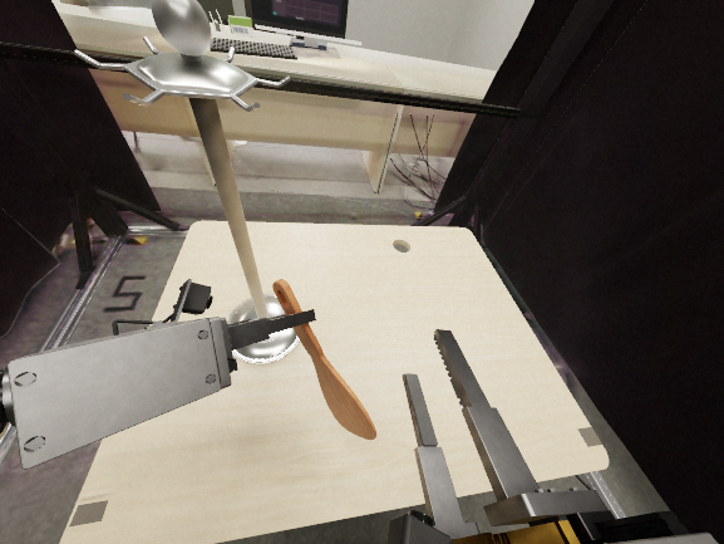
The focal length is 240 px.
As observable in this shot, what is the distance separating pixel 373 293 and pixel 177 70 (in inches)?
18.55

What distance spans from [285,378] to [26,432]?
35.0 cm

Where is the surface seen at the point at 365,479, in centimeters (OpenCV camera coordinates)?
(0.5, 30.5, 35.0)

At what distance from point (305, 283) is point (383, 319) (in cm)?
19.3

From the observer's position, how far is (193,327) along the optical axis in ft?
0.44

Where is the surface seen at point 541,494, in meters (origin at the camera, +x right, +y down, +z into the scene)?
(0.067, 0.084, 0.093)

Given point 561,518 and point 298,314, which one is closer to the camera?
point 561,518

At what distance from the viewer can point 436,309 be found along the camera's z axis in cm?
56.8

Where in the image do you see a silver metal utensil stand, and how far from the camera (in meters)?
(228, 82), 0.171 meters

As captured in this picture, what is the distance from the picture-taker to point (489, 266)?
69.5 cm

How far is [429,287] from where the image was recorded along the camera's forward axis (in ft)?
2.00

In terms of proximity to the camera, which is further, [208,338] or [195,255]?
[195,255]

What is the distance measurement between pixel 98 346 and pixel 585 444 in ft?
2.20

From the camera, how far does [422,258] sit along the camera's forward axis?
0.67m

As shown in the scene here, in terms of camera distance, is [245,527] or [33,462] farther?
[245,527]

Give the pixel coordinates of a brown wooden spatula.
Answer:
(351, 413)

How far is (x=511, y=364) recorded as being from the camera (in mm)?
513

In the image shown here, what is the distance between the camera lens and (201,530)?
0.942 ft

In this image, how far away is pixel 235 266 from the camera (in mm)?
543
